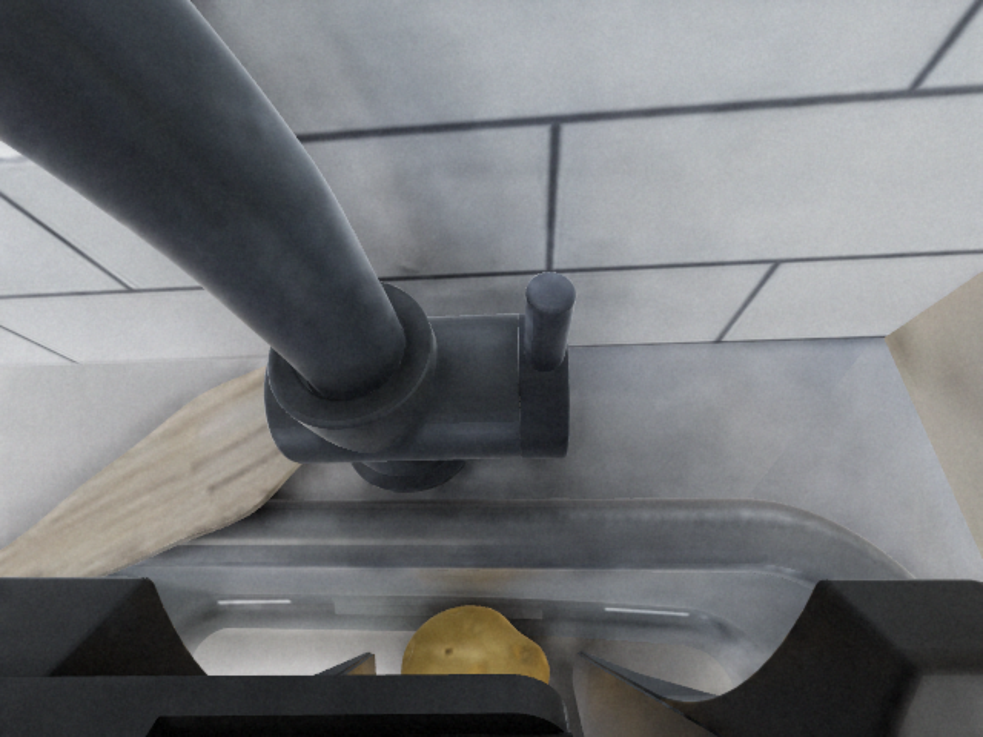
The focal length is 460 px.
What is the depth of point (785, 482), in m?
0.113
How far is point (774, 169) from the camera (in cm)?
7.5
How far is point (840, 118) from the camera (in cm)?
6.7
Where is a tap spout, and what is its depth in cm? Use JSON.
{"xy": [145, 137], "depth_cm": 3.7}
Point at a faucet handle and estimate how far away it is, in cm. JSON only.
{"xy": [544, 361], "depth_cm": 8.4}
